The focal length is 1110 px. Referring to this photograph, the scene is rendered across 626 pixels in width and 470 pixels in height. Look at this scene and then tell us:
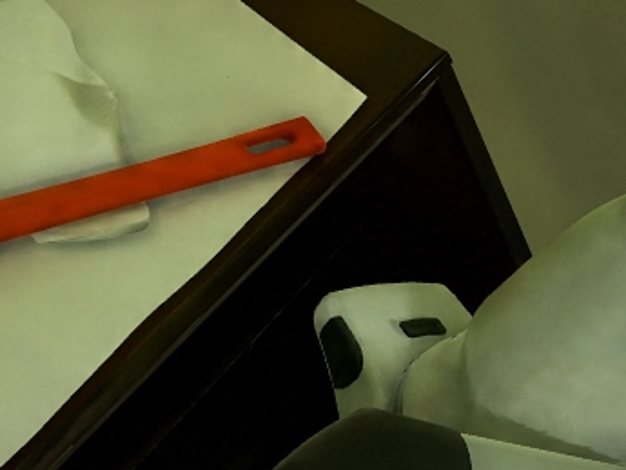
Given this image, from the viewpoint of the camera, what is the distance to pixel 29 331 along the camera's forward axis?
43.7 cm

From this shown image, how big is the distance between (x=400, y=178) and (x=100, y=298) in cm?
26.7

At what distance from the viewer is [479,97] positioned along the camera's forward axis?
1.19m

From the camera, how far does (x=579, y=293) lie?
338 mm

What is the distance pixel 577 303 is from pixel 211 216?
0.687 feet

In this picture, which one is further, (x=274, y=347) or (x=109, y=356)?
(x=274, y=347)

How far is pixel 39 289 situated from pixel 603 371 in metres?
0.23

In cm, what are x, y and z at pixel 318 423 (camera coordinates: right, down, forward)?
(0.4, 12.9, 75.1)

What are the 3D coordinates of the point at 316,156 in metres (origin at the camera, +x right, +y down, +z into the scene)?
(0.002, -0.038, 0.548)

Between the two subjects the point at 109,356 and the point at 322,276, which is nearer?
the point at 109,356

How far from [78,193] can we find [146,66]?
0.355ft

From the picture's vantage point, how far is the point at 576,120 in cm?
113.5

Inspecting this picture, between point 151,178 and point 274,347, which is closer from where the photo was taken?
point 151,178

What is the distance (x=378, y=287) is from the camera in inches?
18.76

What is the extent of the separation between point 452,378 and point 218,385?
28.6 cm

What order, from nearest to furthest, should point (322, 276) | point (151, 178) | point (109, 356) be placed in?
point (109, 356), point (151, 178), point (322, 276)

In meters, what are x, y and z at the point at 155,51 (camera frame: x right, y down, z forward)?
(-0.081, -0.094, 0.572)

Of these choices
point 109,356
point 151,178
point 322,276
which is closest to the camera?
point 109,356

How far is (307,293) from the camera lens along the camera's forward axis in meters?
0.78

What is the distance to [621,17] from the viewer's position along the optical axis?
3.432 feet

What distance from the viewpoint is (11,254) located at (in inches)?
18.16

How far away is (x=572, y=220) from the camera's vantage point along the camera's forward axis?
120.6 centimetres
